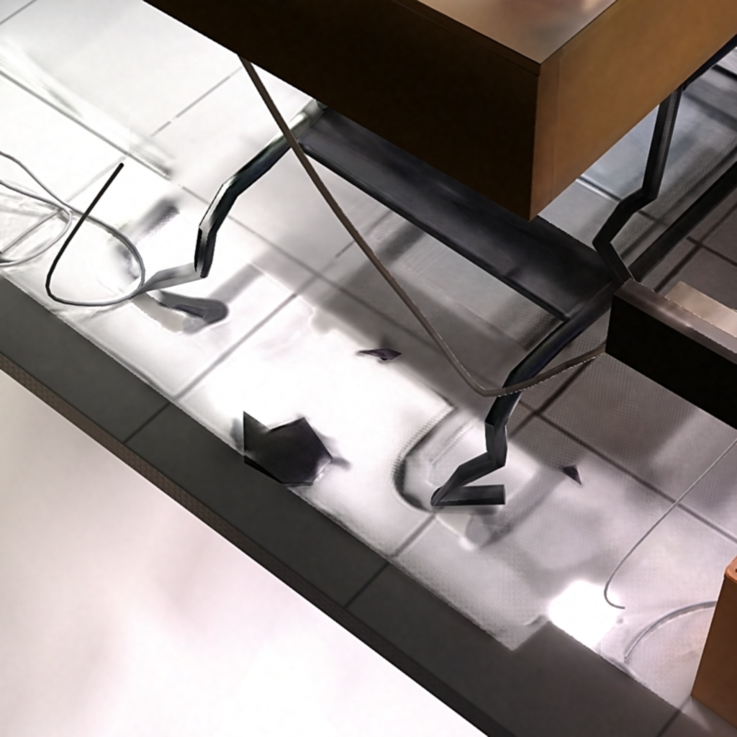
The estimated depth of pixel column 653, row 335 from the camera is 1.45 metres.
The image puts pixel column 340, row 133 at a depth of 2.22 metres.
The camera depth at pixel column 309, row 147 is 2.20 metres.
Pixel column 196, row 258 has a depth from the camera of 2.22 metres.
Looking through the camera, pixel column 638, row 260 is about 2.05 metres away.
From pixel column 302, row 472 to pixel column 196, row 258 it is 0.34 metres.
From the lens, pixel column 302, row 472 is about 2.13 metres away.
